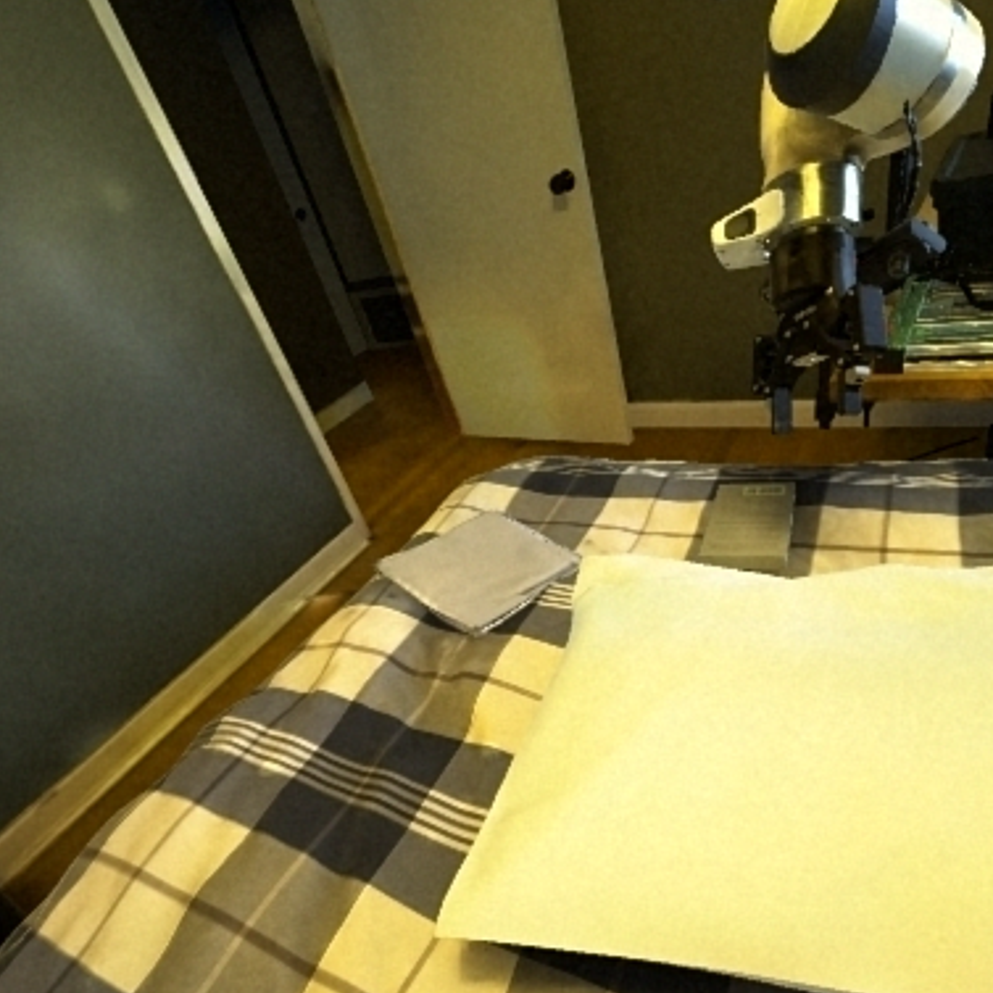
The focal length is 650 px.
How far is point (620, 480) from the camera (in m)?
1.007
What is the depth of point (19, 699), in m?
1.542
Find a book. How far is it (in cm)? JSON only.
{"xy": [765, 522], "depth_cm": 83.9}
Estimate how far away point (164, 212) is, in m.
1.713
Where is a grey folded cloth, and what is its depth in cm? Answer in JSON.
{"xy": [459, 586], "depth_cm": 85.4}
